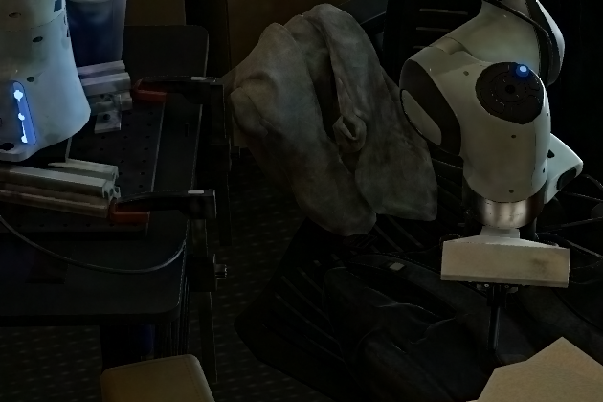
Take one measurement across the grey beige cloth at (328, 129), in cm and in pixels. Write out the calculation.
True size ≈ 27.6 cm
Edges: (275, 23), (375, 221)
Apparent size = √((375 - 275)² + (221 - 23)²) = 222 px
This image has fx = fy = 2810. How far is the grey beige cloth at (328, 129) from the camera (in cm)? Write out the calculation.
Distance from the camera = focal length × true size / apparent size = 2810 × 27.6 / 222 = 349.4 cm
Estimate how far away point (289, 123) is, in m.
3.39
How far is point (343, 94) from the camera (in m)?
3.42
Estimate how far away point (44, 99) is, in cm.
307.8
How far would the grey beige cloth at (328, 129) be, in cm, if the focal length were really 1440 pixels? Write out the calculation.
Distance from the camera = focal length × true size / apparent size = 1440 × 27.6 / 222 = 179.0 cm
